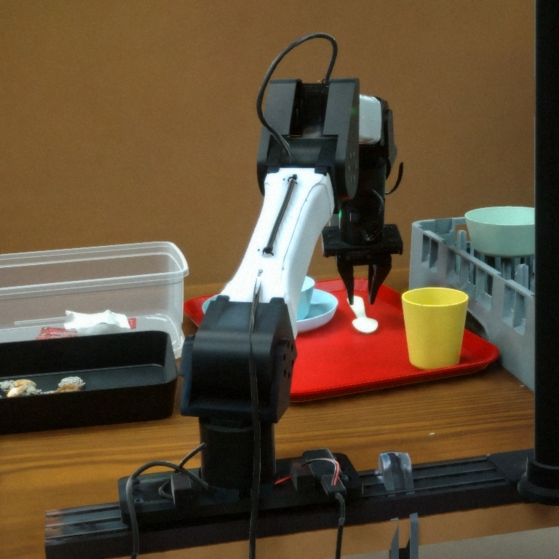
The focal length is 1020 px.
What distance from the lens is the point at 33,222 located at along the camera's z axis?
1.54 m

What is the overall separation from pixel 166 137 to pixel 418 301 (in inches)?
20.94

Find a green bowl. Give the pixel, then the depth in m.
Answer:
[514, 231], 1.299 m

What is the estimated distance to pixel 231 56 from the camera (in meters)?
1.54

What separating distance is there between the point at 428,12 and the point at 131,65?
0.47 m

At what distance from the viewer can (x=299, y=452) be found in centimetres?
99.9

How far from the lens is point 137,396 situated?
3.499 feet

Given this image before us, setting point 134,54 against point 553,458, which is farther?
point 134,54

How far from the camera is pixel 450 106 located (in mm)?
1631

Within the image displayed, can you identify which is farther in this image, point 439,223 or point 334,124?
point 439,223

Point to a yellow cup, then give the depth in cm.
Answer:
[444,333], 116.5 cm

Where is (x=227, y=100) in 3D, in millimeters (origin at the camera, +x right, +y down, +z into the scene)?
(-79, -273, 1559)

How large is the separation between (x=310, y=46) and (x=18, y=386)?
0.71m

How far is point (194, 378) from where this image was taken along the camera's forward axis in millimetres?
833

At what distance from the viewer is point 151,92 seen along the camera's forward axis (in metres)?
1.53

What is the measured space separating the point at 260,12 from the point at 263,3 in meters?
0.01

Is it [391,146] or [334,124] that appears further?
[391,146]

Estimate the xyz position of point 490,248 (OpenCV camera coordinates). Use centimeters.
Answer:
(27.3, -4.0, 132.4)

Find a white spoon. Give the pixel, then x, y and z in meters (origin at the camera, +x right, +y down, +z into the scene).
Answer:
(360, 322), at (0.108, 0.057, 1.365)

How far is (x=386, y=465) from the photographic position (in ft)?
2.91
